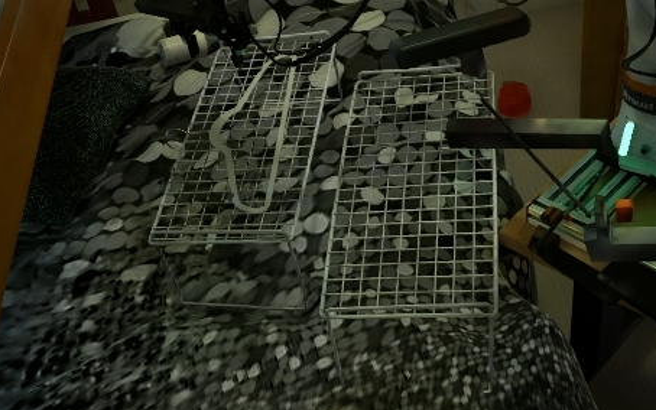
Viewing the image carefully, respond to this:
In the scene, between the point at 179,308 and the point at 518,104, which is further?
the point at 518,104

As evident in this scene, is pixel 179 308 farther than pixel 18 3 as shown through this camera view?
Yes

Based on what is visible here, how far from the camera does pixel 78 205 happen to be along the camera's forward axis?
1830 mm

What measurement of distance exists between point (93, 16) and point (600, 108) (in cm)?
154.9

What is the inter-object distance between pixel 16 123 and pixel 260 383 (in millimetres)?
691

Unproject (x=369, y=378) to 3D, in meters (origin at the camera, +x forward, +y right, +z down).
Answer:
(1.390, 0.063, 0.269)

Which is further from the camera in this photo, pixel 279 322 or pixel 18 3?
pixel 279 322

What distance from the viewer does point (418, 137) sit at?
5.858 feet

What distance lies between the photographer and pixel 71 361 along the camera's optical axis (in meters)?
1.518

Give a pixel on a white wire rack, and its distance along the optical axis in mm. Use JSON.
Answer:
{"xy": [268, 231], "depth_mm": 1423}

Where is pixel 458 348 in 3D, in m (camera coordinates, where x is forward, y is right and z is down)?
(1.410, 0.204, 0.224)

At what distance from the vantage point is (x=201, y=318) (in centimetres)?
155.0

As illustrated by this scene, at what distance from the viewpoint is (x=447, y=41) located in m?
1.099

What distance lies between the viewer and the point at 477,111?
74.38 inches

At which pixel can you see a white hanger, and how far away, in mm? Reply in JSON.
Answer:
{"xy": [223, 149], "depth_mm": 1609}

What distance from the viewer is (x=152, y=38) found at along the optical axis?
6.891 feet

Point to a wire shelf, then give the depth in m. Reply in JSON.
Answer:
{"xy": [337, 316], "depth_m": 1.275}

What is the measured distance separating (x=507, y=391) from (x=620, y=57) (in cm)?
162.1

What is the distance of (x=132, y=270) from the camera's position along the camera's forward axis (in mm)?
1650

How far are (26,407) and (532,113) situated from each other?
6.708ft
